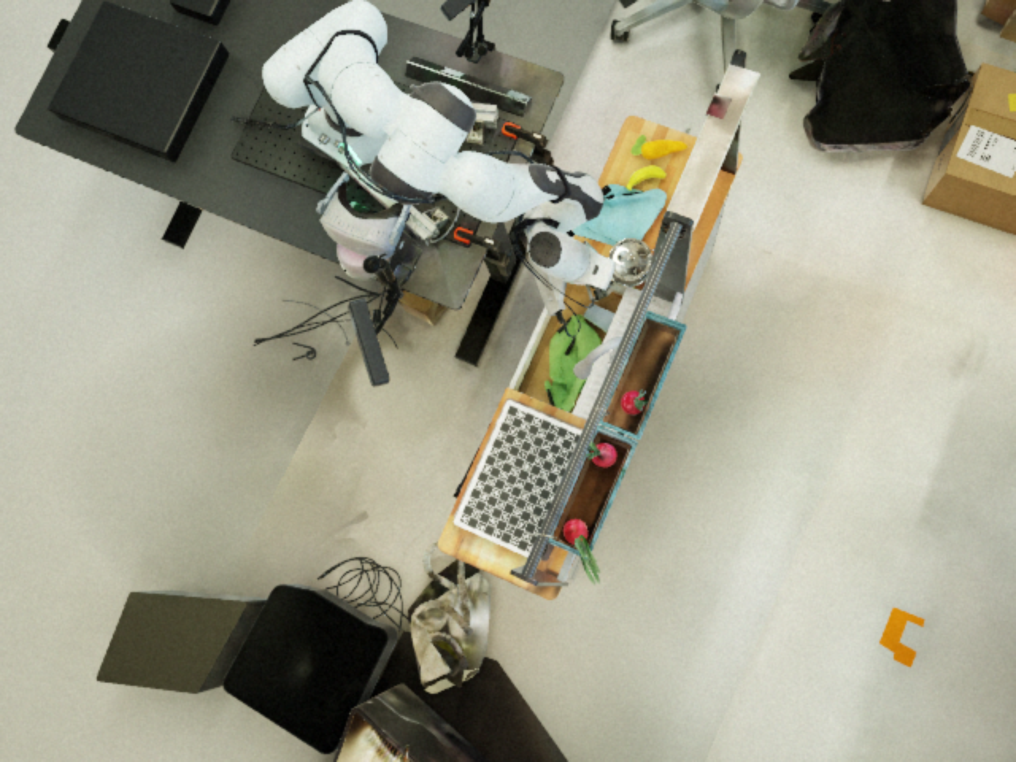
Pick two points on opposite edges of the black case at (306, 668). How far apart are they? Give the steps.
Actual size ≈ 35.4 cm
Edges: (276, 723), (344, 601)
Apparent size = √((344 − 276)² + (723 − 601)²) = 140 px
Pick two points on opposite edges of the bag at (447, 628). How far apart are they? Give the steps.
Actual size ≈ 34.0 cm
Edges: (443, 690), (452, 563)
Apparent size = √((452 − 443)² + (690 − 563)²) = 127 px
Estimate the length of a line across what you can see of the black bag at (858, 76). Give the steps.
Actual size ≈ 50.5 cm
Edges: (789, 76), (971, 76)
Apparent size = 971 − 789 = 182 px
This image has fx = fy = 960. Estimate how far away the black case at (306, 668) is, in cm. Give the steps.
Distance from the camera = focal length × actual size / apparent size = 960 × 35.4 / 140 = 242.7 cm
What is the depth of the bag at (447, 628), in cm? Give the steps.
Distance from the camera = focal length × actual size / apparent size = 960 × 34.0 / 127 = 257.0 cm
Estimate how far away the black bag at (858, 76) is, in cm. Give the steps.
Distance from the camera = focal length × actual size / apparent size = 960 × 50.5 / 182 = 266.4 cm
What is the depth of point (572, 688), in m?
2.594
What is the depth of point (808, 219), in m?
2.770
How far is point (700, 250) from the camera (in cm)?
219.9
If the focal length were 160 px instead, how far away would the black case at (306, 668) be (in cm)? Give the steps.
Distance from the camera = focal length × actual size / apparent size = 160 × 35.4 / 140 = 40.5 cm
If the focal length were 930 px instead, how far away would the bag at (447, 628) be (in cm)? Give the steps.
Distance from the camera = focal length × actual size / apparent size = 930 × 34.0 / 127 = 249.0 cm
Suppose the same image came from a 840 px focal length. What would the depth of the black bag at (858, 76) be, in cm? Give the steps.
Distance from the camera = focal length × actual size / apparent size = 840 × 50.5 / 182 = 233.1 cm
